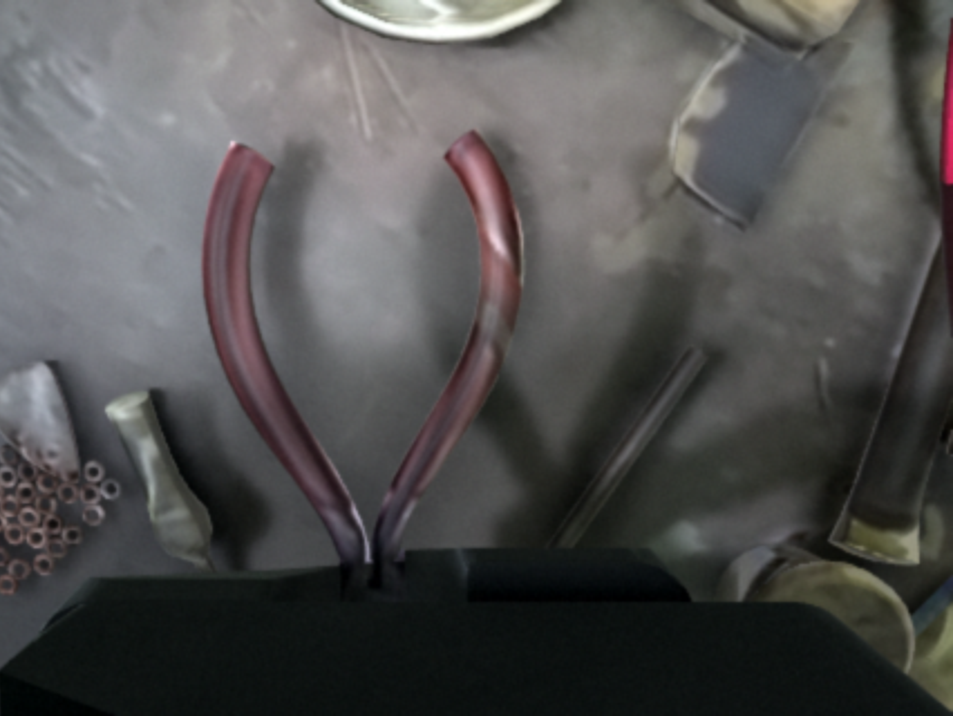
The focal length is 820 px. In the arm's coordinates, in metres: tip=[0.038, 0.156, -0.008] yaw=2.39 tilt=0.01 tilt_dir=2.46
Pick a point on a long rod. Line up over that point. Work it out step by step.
Long rod: pixel (564, 533)
Going straight down, the gripper lands at: (373, 541)
Offset right in the picture ≈ 0.040 m
Offset up in the picture ≈ 0.004 m
Picture right, in the arm's axes = (cos(yaw), sin(yaw)) = (cos(2.39), sin(2.39)) = (-0.731, 0.683)
Picture up, in the arm's axes = (-sin(yaw), cos(yaw)) = (-0.683, -0.731)
Move = offset right × picture right + offset up × picture up = 0.040 × (-0.731, 0.683) + 0.004 × (-0.683, -0.731) = (-0.032, 0.024) m
Goal = tip + move = (0.038, 0.156) + (-0.032, 0.024) = (0.006, 0.180) m
Length of the move = √((-0.032)² + 0.024²) = 0.040 m
Lined up to begin with (within 0.02 m)? 0.040 ≥ 0.02, so no
